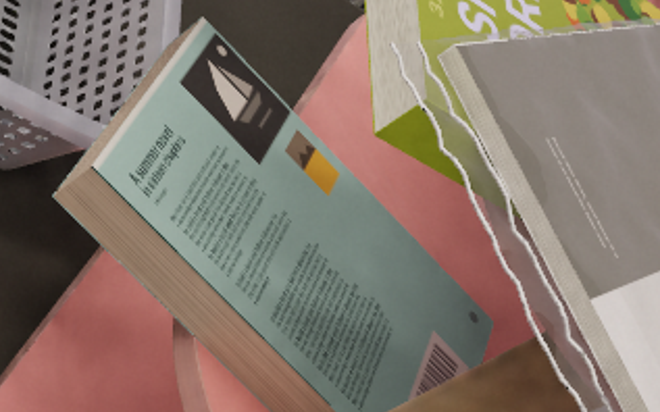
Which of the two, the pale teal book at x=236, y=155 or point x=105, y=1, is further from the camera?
Between the pale teal book at x=236, y=155 and point x=105, y=1, the more distant from the lens is point x=105, y=1.
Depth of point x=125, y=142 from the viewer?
Relative to the camera, point x=125, y=142 sits at a depth of 59.1 centimetres.
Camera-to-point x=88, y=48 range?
Relative to the camera, point x=88, y=48 sits at a depth of 86.5 centimetres.
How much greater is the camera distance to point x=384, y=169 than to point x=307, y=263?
Point x=384, y=169 is farther from the camera than point x=307, y=263 by 12.3 centimetres.
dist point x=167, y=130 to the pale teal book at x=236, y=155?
A straight line from point x=167, y=130 to the pale teal book at x=236, y=155 would be 3.8 centimetres long.
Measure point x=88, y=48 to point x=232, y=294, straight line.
Point x=88, y=48 and point x=232, y=294 sit about 31.7 centimetres from each other.
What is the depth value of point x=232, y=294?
The distance between the lens and point x=232, y=294 is 59.4 centimetres.
